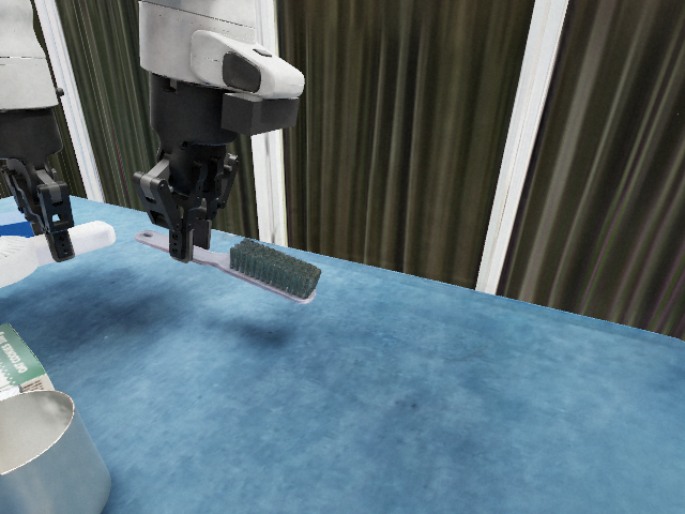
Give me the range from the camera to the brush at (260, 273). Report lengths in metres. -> 0.382 meters
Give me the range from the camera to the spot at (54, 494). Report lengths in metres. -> 0.225 meters
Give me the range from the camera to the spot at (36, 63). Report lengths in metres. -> 0.391 meters
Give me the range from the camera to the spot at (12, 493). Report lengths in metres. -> 0.209 meters
